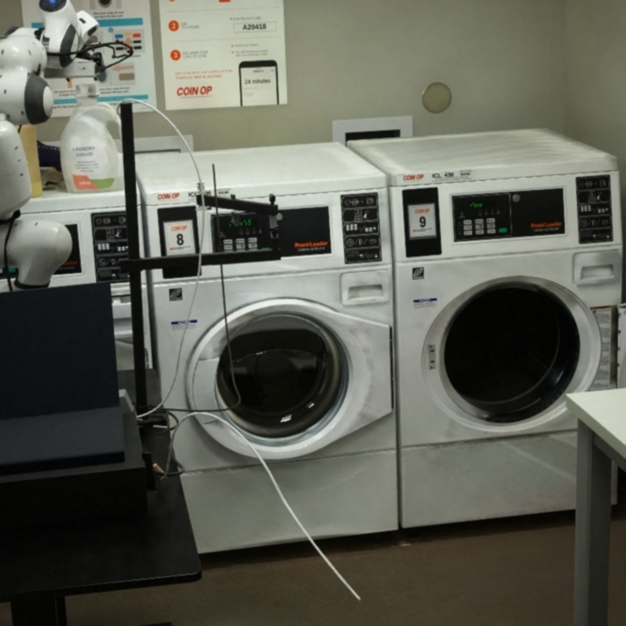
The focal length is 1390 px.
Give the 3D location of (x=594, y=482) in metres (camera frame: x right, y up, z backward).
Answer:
(0.550, -0.332, -2.716)

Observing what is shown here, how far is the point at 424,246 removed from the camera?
3976mm

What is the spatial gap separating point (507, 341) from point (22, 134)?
5.927 feet

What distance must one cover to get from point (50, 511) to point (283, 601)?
1410mm

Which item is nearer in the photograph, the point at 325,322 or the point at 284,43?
the point at 325,322

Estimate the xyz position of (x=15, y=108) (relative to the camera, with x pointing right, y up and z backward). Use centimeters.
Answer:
(-65.6, 45.1, -307.1)

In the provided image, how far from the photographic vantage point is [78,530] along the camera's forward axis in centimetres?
259.7

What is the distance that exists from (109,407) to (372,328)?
122.9 centimetres

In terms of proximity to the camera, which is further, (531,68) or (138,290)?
(531,68)

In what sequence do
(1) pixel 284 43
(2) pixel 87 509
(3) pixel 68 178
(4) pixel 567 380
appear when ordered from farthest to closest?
(1) pixel 284 43
(4) pixel 567 380
(3) pixel 68 178
(2) pixel 87 509

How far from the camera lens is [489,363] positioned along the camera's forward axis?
4677 mm

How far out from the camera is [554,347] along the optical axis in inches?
180.33

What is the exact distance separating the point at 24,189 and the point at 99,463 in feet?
2.51

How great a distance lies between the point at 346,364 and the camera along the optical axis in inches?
157.38

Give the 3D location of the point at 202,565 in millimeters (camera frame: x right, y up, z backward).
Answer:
(-328, -750, -4132)

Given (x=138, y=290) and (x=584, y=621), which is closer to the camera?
(x=584, y=621)

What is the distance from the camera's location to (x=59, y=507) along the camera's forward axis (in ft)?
8.60

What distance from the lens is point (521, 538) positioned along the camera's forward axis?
4.23 m

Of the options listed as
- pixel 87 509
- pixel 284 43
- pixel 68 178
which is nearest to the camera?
pixel 87 509

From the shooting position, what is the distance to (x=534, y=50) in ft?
15.45

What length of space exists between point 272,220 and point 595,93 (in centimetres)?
167.4

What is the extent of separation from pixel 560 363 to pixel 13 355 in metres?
1.97

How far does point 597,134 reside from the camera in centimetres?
451.9
